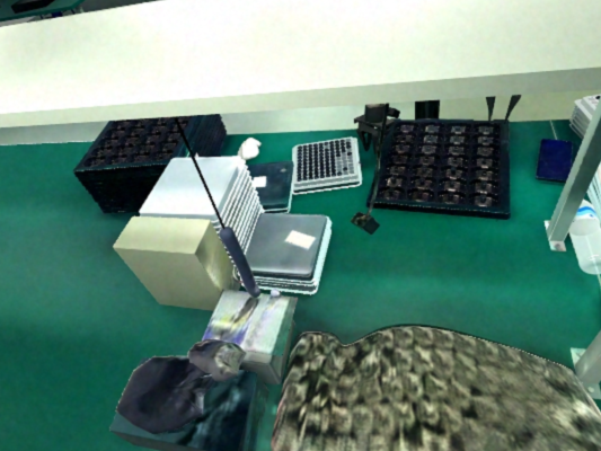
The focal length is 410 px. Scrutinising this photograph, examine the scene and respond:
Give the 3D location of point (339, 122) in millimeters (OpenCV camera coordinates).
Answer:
(266, -702, 2786)

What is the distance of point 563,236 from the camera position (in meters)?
0.980

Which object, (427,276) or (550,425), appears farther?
(427,276)

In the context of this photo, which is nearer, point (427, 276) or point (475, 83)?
point (475, 83)

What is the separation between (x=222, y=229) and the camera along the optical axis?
2.516 feet

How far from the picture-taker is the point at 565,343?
841mm

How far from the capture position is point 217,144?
4.838 feet

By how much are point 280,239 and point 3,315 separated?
850mm

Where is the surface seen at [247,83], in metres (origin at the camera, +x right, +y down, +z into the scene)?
(-0.060, -0.161, 0.460)

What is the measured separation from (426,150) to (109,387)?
3.570 feet

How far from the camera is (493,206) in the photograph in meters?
1.075

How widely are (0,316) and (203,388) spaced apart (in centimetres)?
79.5

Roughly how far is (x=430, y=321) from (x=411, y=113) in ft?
6.754

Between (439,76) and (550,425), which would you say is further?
(550,425)

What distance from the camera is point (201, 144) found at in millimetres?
1354

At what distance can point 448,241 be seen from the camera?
3.460 ft

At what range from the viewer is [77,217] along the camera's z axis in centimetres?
142.0
